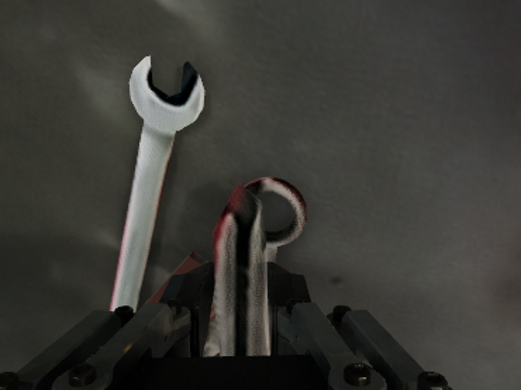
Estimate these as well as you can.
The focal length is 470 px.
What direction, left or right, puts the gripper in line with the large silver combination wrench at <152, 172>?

Left!

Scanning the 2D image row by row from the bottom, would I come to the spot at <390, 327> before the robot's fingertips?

Yes.

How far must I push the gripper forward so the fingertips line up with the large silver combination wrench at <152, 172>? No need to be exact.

That'd be 0.01 m.

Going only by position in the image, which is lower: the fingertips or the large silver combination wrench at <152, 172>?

In the image, the fingertips appear lower than the large silver combination wrench at <152, 172>.

